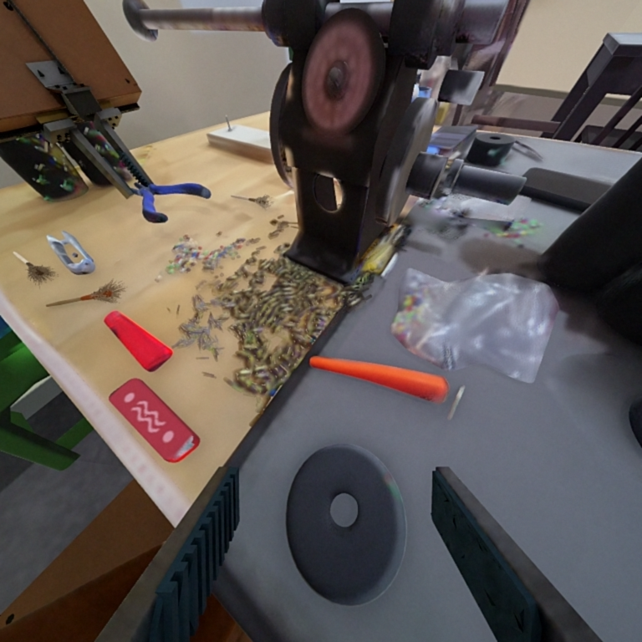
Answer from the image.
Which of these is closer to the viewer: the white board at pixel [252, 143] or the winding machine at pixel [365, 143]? the winding machine
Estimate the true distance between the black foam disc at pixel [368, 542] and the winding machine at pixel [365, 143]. 9.1 inches
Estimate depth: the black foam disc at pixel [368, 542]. 4.0 inches
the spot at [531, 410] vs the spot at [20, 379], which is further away the spot at [20, 379]
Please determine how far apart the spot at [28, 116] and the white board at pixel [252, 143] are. 11.6 inches
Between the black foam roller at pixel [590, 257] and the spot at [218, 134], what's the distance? 25.1 inches
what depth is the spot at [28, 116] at 8.3 inches
